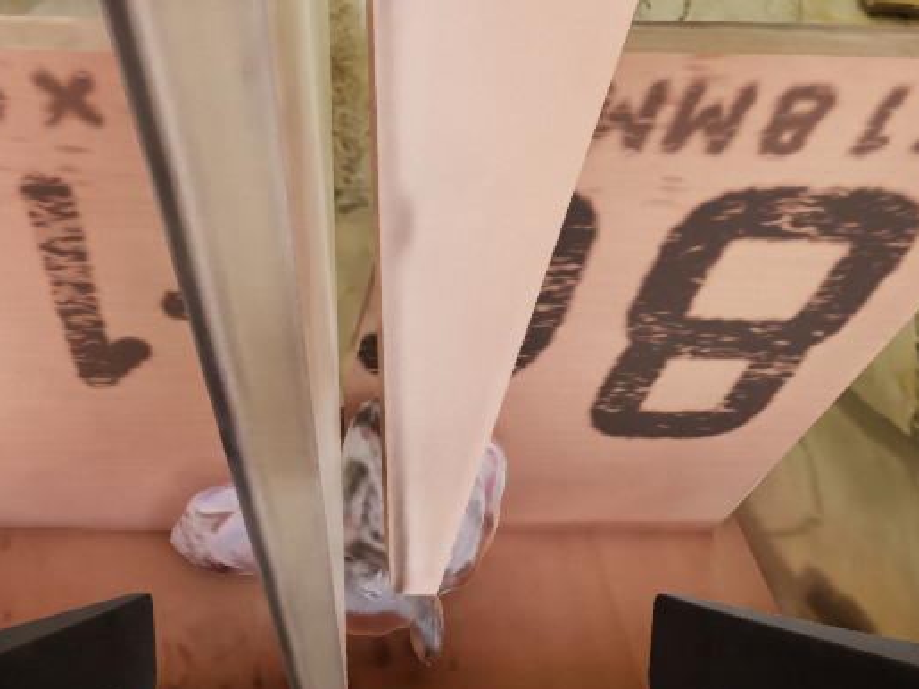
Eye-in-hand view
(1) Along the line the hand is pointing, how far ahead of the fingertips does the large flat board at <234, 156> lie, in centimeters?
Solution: 0.9 centimeters
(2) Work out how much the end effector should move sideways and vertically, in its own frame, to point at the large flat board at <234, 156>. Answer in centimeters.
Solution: 2.3 centimeters to the left, then 6.6 centimeters up
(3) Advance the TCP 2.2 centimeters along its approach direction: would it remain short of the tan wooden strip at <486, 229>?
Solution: No
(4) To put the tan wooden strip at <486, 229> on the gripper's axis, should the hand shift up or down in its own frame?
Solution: Up
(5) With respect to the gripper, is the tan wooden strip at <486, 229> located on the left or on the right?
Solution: Right
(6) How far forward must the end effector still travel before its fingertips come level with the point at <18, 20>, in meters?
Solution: 0.138 meters
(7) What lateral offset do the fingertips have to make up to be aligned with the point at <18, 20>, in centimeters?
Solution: 10.4 centimeters to the left
